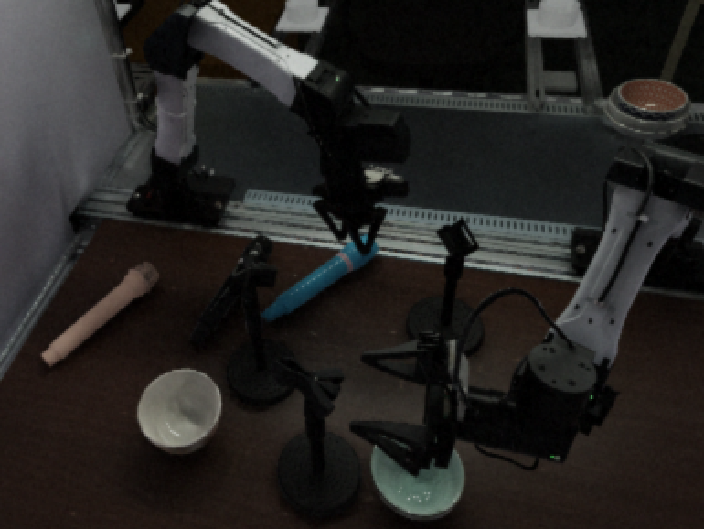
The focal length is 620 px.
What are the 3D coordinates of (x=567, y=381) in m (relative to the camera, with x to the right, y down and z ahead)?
(0.184, 0.100, 0.620)

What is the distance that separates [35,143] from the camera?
1.025 meters

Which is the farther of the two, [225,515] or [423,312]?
[423,312]

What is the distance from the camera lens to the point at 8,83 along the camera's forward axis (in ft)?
3.034

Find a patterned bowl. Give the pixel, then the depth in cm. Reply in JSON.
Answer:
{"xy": [657, 105], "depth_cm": 134.5}

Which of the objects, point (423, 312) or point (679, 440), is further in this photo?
point (423, 312)

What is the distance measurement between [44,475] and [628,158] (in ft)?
2.717

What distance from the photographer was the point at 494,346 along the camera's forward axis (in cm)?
100.8

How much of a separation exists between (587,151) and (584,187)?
11.3cm

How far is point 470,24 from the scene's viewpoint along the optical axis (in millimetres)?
2231

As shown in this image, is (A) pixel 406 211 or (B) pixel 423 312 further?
(A) pixel 406 211

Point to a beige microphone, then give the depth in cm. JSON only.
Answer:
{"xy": [83, 326], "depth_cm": 96.8}

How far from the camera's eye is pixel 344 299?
106.1 centimetres

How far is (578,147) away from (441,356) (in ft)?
2.760

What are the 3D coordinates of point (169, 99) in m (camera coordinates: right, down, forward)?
(-0.295, -0.267, 0.949)

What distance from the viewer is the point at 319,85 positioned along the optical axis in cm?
83.1

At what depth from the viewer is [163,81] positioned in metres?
0.917

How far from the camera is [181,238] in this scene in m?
1.149

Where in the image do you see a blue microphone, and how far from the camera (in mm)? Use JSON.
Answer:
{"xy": [344, 257], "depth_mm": 1069}

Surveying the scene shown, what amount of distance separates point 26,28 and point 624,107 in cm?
112.0

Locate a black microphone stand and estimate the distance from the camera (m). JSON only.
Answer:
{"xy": [328, 467], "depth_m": 0.851}
